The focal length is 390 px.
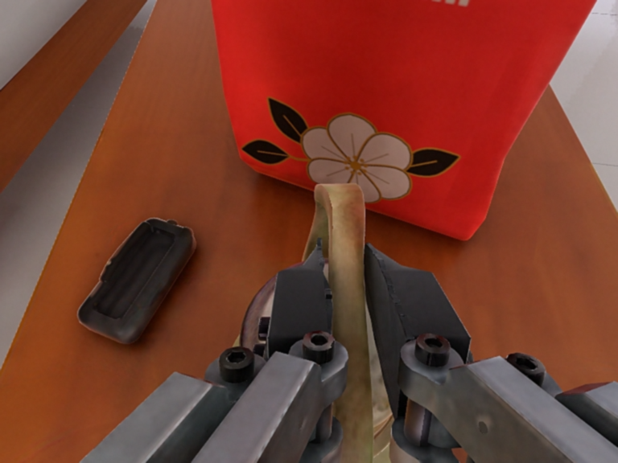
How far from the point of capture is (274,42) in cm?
27.4

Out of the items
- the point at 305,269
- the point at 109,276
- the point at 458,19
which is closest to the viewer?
the point at 305,269

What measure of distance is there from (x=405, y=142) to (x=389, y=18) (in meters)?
0.092

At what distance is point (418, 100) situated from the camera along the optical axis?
272mm

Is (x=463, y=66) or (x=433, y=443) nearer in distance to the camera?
(x=433, y=443)

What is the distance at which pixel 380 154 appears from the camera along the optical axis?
0.319m

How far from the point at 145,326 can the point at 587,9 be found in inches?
14.33

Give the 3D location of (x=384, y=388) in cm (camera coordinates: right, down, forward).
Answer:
(2.5, 5.2, 13.0)

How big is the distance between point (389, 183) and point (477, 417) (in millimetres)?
299

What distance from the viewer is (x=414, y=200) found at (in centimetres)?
34.6

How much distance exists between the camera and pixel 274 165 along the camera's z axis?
37.4cm

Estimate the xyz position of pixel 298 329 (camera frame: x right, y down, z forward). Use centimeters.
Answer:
(-0.2, 1.8, 7.3)

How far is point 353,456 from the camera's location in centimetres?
9.2

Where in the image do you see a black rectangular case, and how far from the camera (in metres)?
[129,280], 0.335 metres

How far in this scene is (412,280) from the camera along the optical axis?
9.0cm

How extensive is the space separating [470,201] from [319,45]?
0.174 meters

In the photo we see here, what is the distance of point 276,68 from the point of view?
291mm

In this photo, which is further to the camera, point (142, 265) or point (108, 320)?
point (142, 265)
